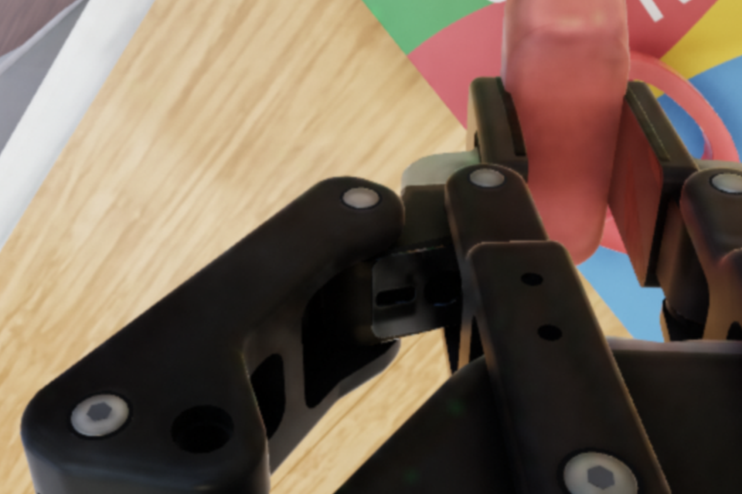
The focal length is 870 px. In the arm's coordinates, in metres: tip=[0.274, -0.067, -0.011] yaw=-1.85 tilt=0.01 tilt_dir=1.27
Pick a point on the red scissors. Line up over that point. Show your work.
Red scissors: at (711, 125)
Going straight down, the gripper lands at: (522, 33)
Gap right in the image ≈ 0.048 m
Gap up in the image ≈ -0.021 m
Image right, in the arm's axes = (cos(yaw), sin(yaw)) = (cos(-1.85), sin(-1.85)) = (-0.276, -0.961)
Image up, in the arm's axes = (-sin(yaw), cos(yaw)) = (0.961, -0.276)
Move = gap right × image right + gap up × image up = 0.048 × (-0.276, -0.961) + (-0.021) × (0.961, -0.276) = (-0.033, -0.040) m
New position = tip + move = (0.274, -0.067) + (-0.033, -0.040) = (0.241, -0.107) m
Distance to move = √((-0.033)² + (-0.040)²) = 0.052 m
Lined up already (within 0.02 m)? 0.052 ≥ 0.02, so no
